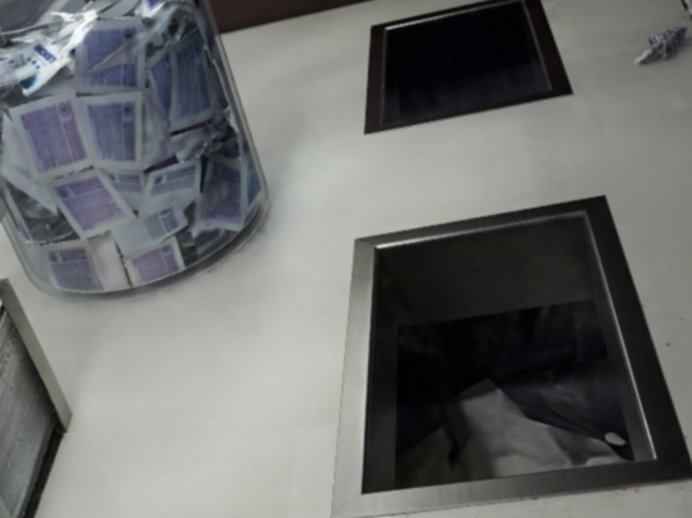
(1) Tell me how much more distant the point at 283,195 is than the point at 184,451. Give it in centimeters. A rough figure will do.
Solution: 26 cm.
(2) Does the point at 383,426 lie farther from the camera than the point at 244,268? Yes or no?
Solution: No.
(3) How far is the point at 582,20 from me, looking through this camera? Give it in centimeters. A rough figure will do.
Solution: 105 cm.
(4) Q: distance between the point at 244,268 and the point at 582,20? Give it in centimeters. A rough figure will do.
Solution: 48 cm.
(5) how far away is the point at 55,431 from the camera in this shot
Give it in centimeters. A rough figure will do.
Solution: 67 cm.
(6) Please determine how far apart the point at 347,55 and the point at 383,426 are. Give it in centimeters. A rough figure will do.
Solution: 57 cm.
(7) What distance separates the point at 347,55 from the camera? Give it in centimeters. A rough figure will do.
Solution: 113 cm.
